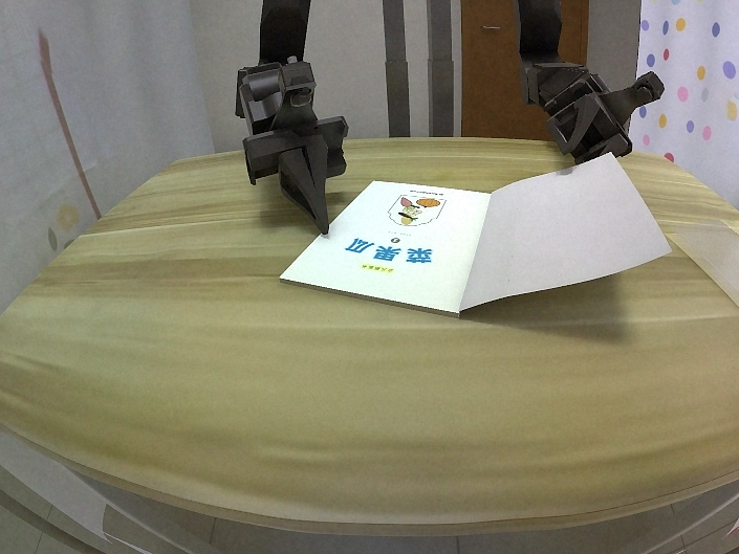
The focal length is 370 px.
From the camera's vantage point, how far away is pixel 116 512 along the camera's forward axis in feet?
2.40

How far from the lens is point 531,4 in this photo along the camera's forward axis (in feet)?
1.66

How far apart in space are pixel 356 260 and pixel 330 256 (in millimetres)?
24

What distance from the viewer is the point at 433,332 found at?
23.6cm

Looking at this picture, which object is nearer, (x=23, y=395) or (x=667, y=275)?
(x=23, y=395)

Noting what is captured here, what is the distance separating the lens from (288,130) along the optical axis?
0.32 metres

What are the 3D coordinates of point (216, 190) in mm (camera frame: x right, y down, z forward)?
(-215, -122, 484)

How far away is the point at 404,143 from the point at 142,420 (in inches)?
21.08

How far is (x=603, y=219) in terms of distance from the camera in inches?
8.99

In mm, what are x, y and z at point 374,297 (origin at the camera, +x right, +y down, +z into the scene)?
(4, 15, 262)

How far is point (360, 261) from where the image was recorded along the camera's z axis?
299mm

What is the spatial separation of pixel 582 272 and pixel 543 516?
0.454 feet

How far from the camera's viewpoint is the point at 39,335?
10.01 inches

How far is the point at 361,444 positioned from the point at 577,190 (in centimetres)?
27.2

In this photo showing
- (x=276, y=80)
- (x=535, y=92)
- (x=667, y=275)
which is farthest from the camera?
(x=535, y=92)

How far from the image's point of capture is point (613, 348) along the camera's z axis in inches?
8.10

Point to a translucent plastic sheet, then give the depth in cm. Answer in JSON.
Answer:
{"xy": [731, 264], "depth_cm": 24.3}

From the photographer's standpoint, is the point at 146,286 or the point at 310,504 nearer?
the point at 310,504
